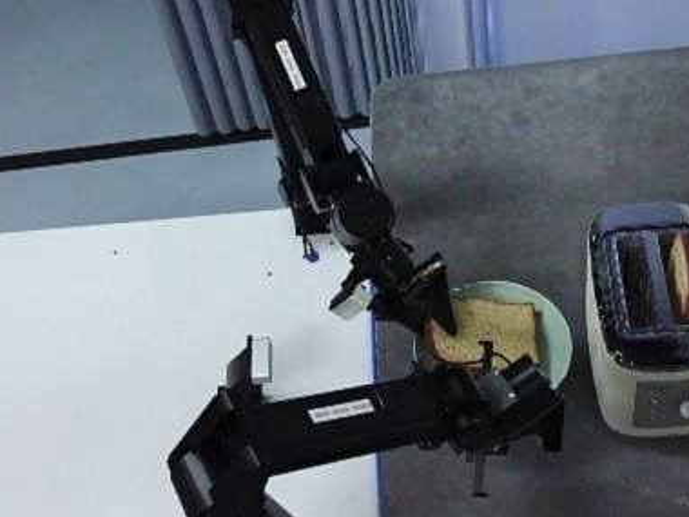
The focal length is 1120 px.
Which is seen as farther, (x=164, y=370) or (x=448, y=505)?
(x=164, y=370)

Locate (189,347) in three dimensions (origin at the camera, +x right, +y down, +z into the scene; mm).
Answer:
(-214, 123, 1587)

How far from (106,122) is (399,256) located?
1.844 meters

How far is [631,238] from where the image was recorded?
4.558 feet

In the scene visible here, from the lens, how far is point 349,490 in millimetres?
1423

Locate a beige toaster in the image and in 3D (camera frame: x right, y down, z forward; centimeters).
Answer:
(650, 351), at (35.1, 10.6, 127.6)

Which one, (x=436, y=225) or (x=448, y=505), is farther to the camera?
(x=436, y=225)

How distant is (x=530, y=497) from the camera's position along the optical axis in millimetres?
1384

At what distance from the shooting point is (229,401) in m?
0.997

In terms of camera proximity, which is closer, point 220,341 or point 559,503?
point 559,503

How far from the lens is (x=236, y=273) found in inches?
65.35

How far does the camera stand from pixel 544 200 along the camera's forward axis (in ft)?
5.487

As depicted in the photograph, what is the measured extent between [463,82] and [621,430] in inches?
27.71

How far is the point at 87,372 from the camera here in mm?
1580

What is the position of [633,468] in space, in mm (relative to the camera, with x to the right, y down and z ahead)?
(359, 261, 1386)

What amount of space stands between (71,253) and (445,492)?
0.688 meters

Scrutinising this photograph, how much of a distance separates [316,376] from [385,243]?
26.4 centimetres

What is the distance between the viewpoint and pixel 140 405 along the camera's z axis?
1537 mm
